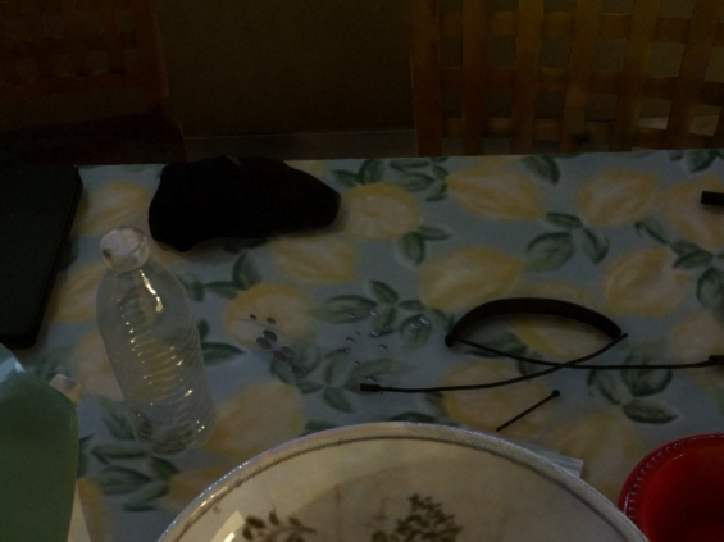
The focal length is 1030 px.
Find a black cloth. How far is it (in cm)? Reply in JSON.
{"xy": [223, 204], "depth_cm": 89.9}
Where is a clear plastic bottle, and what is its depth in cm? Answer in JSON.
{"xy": [167, 387], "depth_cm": 69.3}
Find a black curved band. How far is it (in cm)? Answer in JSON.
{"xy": [491, 309], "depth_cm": 81.2}
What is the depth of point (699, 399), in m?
0.749
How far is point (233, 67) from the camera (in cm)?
190.1
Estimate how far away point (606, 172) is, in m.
0.923
